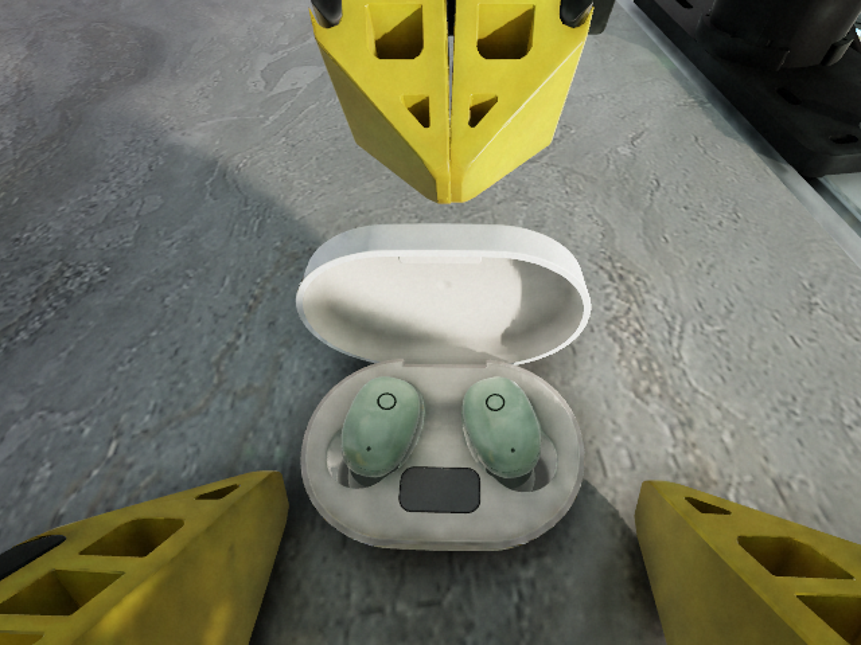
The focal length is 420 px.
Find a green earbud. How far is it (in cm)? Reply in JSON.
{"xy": [503, 442], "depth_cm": 8.1}
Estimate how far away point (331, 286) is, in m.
0.091
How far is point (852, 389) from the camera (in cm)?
11.3
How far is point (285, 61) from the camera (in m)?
0.232
